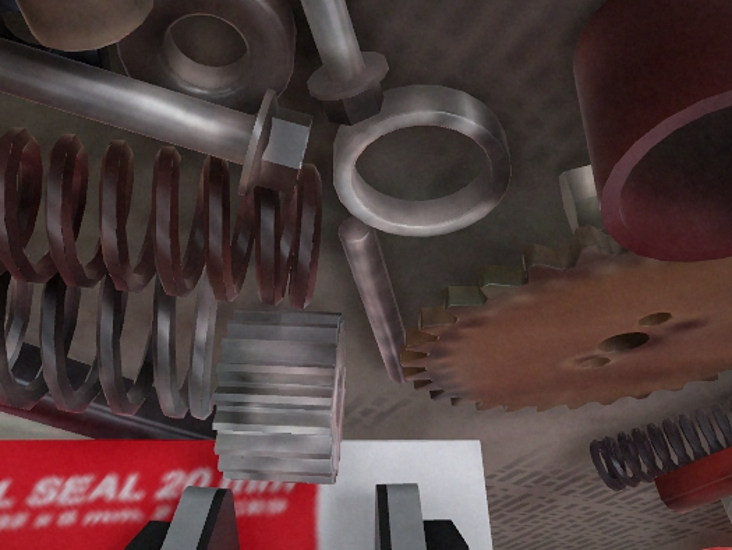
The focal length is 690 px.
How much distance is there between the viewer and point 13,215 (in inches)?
3.03

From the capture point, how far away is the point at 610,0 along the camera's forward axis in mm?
73

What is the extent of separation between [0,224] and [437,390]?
0.079m

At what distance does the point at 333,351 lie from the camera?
0.104 metres

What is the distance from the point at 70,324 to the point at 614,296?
84mm

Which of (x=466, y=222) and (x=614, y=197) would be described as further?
(x=466, y=222)

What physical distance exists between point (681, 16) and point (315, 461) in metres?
0.076

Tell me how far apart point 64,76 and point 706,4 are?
0.207 feet

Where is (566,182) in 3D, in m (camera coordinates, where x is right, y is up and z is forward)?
(0.025, 0.012, 0.088)

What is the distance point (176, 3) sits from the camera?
0.225ft

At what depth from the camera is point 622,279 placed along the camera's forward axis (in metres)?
0.092

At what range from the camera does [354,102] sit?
75 mm

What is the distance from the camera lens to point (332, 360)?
0.105 metres

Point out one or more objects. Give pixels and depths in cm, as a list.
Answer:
- coil spring [112, 299]: 9.4 cm
- small flanged bolt [338, 78]: 7.5 cm
- small silver gear [279, 419]: 10.2 cm
- dark red hollow cylinder [727, 183]: 7.6 cm
- steel bush [414, 108]: 8.0 cm

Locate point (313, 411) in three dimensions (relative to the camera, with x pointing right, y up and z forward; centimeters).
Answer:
(-0.8, -2.0, 10.3)

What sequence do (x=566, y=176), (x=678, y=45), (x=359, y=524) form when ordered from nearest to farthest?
(x=678, y=45), (x=566, y=176), (x=359, y=524)

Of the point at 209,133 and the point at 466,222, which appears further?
the point at 466,222

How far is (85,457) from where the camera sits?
0.440ft
